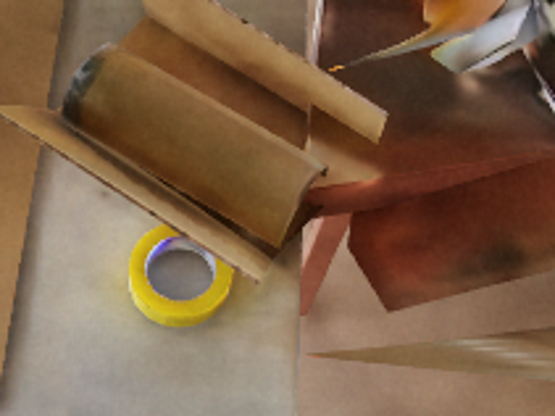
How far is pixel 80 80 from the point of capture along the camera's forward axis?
1.327 m

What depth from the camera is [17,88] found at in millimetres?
1435

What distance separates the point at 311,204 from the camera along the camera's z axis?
140.1 cm

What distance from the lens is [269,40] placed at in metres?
1.295

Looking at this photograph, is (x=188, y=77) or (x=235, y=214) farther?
(x=188, y=77)

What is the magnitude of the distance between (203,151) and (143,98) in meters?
0.098

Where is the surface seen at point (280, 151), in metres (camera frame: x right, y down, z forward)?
(0.004, -0.069, 1.311)

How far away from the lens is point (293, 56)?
129.3 centimetres

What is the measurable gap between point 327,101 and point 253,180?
157 millimetres

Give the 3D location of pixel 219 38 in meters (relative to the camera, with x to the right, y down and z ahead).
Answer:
(-0.074, -0.221, 1.404)

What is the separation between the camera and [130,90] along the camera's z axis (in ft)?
4.332

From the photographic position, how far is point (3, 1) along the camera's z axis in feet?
4.870

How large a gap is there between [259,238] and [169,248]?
0.374 ft

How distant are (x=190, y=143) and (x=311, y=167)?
0.486 feet

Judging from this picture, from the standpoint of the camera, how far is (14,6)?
1.483m
